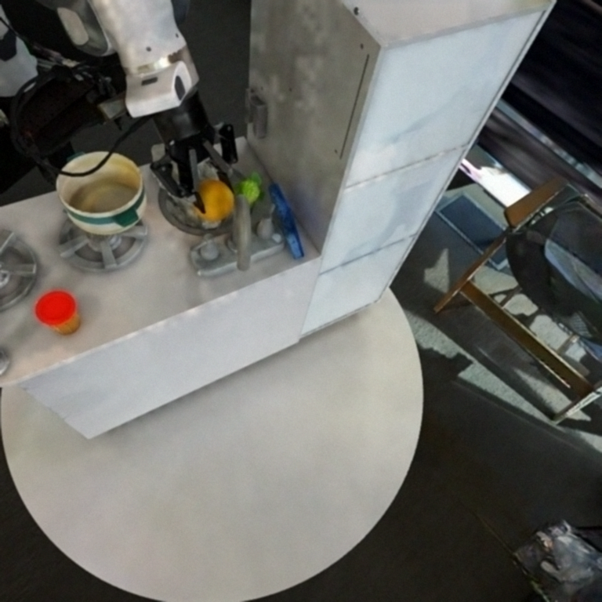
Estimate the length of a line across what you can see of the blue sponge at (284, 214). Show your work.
Real span ≈ 13.0 cm
Endpoints: (272, 184), (301, 257)
Apparent span = sqrt((301 - 272)^2 + (257 - 184)^2) = 79 px
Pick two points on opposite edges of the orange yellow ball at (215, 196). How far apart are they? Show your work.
Real span ≈ 6.5 cm
Endpoints: (206, 220), (222, 181)
Apparent span = sqrt((222 - 206)^2 + (220 - 181)^2) = 42 px
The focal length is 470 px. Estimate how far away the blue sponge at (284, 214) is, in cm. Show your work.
Distance = focal length * real span / apparent span = 470 * 13.0 / 79 = 77.3 cm
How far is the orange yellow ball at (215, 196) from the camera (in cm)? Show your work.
Distance = focal length * real span / apparent span = 470 * 6.5 / 42 = 72.7 cm
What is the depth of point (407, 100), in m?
0.577
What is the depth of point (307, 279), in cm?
85.4
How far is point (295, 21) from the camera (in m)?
0.590
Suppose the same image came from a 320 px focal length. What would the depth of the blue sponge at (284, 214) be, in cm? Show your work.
Distance = focal length * real span / apparent span = 320 * 13.0 / 79 = 52.7 cm
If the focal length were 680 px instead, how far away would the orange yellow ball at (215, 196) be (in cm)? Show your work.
Distance = focal length * real span / apparent span = 680 * 6.5 / 42 = 105.2 cm
